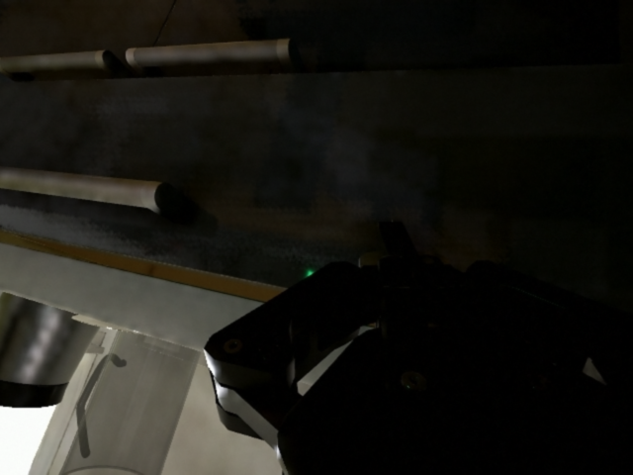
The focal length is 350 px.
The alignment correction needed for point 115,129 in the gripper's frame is 19.6 centimetres to the left and 3.3 centimetres up.
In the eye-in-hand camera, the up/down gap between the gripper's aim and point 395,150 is 3.4 centimetres up.
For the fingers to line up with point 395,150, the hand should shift 0.9 centimetres to the right.
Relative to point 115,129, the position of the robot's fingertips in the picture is lower.
